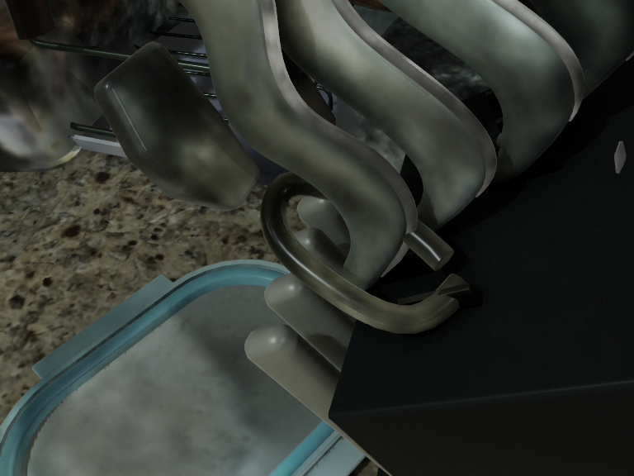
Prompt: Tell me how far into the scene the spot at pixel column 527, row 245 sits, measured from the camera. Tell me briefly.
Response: Close to 15.5 centimeters.

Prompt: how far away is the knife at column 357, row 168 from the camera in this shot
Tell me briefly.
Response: Roughly 14.7 centimeters.

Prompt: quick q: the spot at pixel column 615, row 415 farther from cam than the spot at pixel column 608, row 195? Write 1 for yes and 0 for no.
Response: 0

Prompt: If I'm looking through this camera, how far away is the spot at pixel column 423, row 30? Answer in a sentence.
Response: Its depth is about 14.8 centimeters.

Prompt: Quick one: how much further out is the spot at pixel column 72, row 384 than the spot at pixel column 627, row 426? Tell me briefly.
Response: Close to 20.5 centimeters.

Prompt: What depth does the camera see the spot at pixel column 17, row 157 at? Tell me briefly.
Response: 46.0 centimeters or so.

